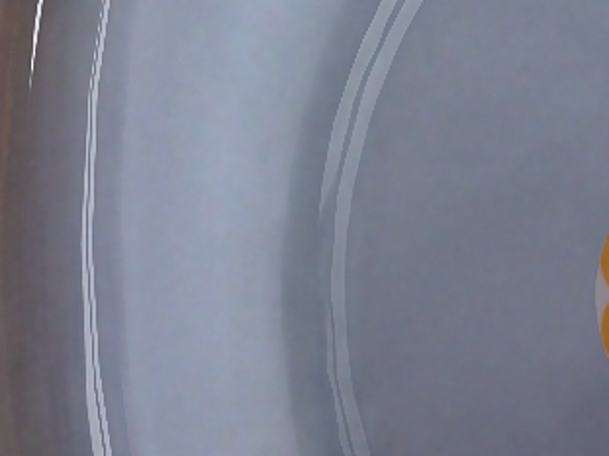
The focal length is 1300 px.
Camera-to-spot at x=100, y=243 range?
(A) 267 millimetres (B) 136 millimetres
B
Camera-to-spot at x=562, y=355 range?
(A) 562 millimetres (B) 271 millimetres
B
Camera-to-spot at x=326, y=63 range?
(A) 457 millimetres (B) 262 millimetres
B
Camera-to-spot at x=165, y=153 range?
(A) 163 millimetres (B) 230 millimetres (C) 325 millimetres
A
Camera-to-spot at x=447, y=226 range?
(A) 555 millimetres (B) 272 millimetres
B
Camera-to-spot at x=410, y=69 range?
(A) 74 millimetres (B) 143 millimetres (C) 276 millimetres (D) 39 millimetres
C
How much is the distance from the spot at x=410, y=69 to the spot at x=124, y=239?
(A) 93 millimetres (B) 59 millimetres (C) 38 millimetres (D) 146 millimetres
D
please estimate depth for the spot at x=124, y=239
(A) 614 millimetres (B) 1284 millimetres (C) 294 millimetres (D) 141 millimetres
D
